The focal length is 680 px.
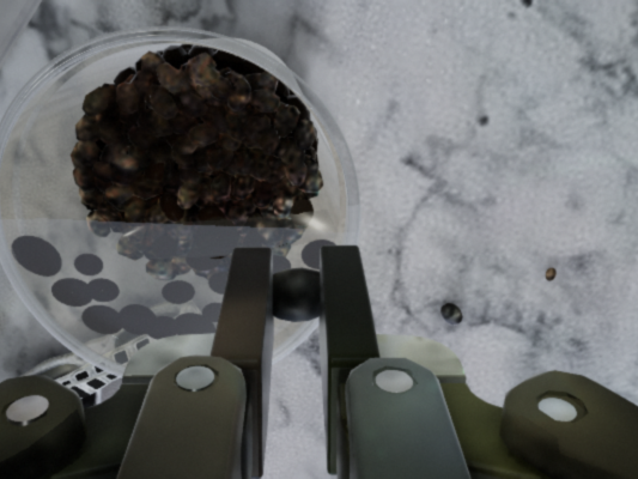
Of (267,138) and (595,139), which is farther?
(595,139)

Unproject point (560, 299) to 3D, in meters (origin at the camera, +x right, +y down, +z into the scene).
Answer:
(0.115, 0.029, 0.327)

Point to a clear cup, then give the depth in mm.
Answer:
(98, 271), 183 mm

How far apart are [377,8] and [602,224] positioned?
0.14 m

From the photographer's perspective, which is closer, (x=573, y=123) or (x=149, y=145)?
(x=149, y=145)

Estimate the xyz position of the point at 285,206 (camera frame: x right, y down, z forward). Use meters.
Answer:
(-0.010, -0.010, 0.211)

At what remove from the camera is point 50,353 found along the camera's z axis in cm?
34.2

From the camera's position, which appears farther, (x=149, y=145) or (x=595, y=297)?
(x=595, y=297)

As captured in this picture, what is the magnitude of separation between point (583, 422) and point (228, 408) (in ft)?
0.13

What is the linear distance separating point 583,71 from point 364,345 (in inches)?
9.07

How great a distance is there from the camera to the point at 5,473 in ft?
0.23

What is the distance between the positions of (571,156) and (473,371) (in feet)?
0.38

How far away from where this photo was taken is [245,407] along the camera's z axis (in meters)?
0.09

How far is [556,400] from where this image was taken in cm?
8.0

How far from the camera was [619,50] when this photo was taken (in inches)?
11.01

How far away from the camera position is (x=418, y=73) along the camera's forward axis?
28.4 cm

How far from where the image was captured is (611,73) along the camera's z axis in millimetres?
283

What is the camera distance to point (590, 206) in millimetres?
308
